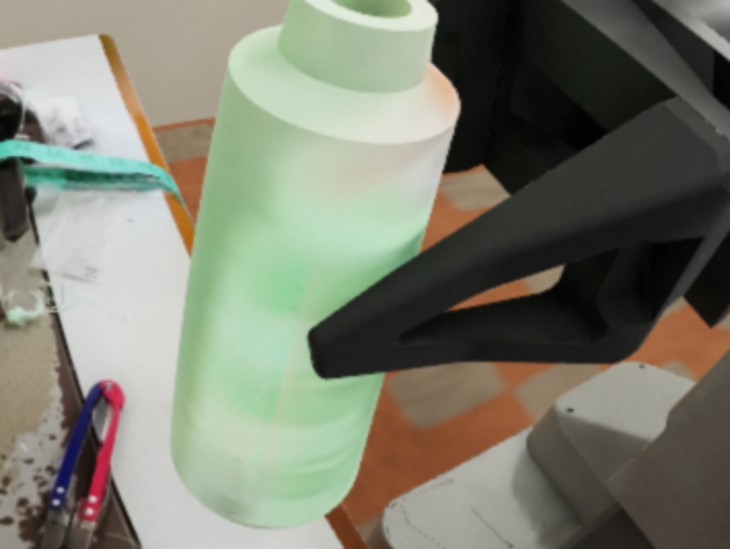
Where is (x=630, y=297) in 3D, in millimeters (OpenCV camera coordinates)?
(57, 5, 135)

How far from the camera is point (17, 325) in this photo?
14.44 inches

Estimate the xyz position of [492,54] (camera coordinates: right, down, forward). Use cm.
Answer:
(3.0, -5.4, 15.2)

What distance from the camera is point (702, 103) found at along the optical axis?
10.9cm

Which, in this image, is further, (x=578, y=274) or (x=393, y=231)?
(x=578, y=274)

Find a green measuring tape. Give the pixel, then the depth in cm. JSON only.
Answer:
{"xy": [120, 165], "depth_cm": 45.0}

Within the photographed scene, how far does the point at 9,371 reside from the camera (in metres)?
0.346

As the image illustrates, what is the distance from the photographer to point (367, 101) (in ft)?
0.306

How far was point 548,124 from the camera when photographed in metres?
0.184

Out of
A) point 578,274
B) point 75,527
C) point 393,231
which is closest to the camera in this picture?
point 393,231

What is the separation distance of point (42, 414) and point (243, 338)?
0.906ft

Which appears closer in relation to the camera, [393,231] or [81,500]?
[393,231]

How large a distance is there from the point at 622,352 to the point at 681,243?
0.122 feet

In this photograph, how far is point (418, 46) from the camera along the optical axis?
0.303 feet

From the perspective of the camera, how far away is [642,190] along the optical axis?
100mm

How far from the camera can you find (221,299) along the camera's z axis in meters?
0.117

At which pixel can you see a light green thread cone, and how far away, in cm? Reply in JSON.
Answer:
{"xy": [350, 70], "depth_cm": 9.1}

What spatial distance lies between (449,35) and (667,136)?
0.204 feet

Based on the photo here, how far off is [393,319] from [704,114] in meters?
0.067
